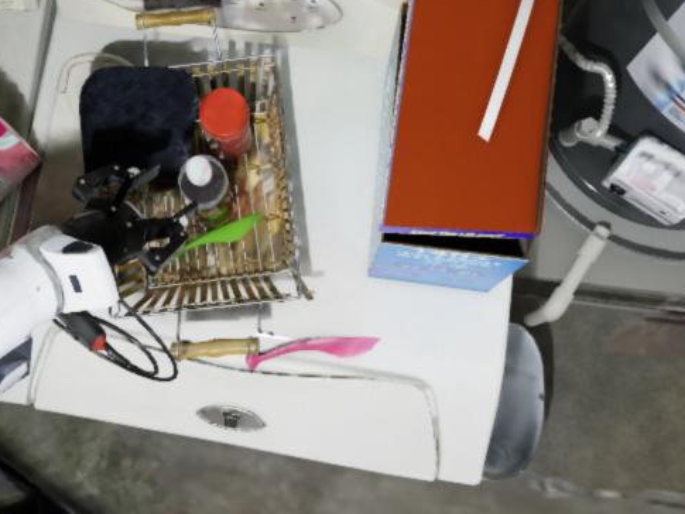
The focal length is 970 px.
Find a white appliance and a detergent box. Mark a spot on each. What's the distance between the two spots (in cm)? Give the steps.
White appliance: at (350, 420), depth ≈ 129.7 cm
Detergent box: at (442, 233), depth ≈ 102.7 cm
Offset across the image ≈ 27.1 cm
Depth offset = 129.7 - 102.7 = 27.0 cm
Total distance = sqrt(offset across the image^2 + depth offset^2) = sqrt(27.1^2 + 27.0^2) = 38.3 cm
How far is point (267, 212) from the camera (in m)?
1.324
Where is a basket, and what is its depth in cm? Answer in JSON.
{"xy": [249, 178], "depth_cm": 133.6}
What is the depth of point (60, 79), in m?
1.393
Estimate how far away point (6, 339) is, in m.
0.939
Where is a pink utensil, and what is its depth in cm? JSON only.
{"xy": [350, 349], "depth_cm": 127.1}
